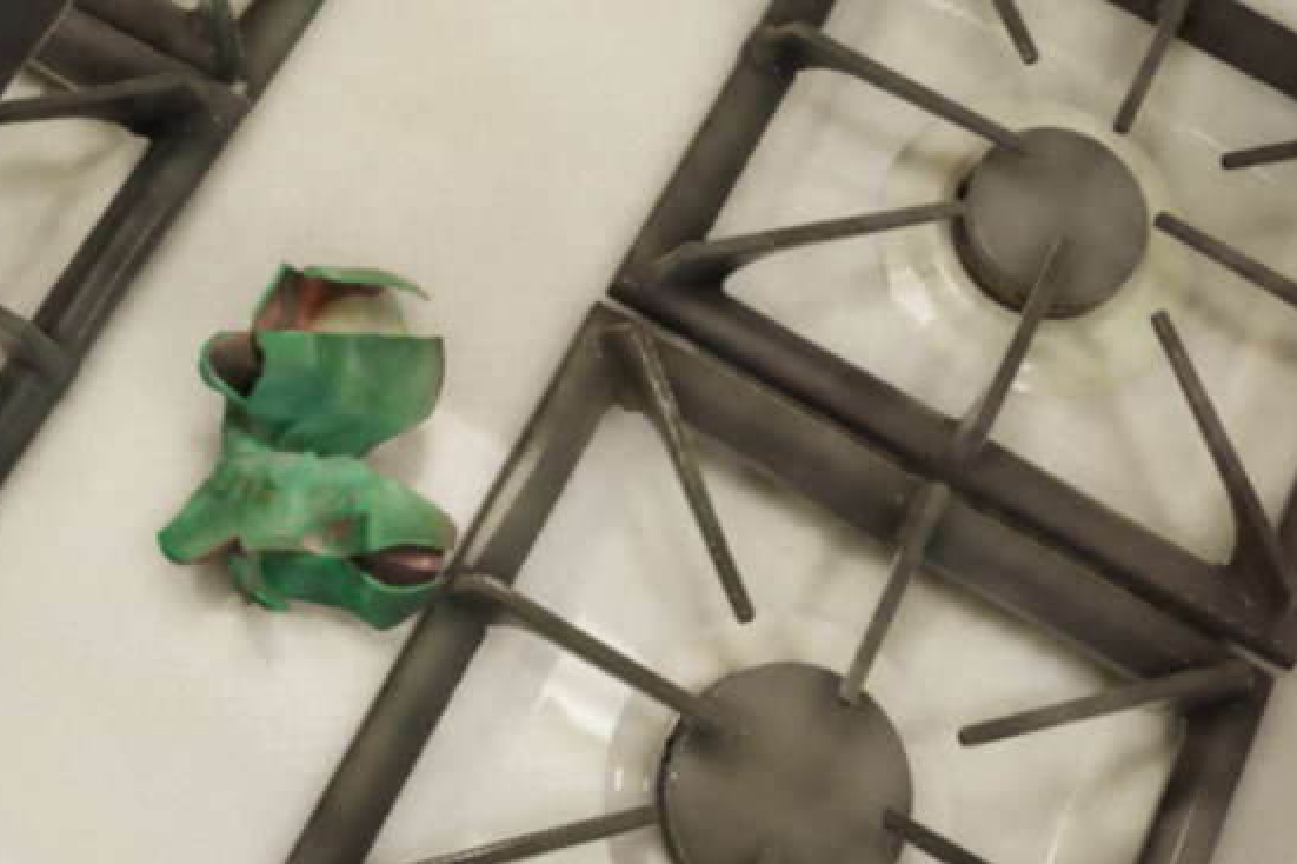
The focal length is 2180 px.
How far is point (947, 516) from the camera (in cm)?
72.3
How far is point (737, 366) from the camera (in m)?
0.741
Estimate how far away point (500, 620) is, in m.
0.679
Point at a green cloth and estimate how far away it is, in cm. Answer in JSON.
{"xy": [311, 479], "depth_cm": 67.7}
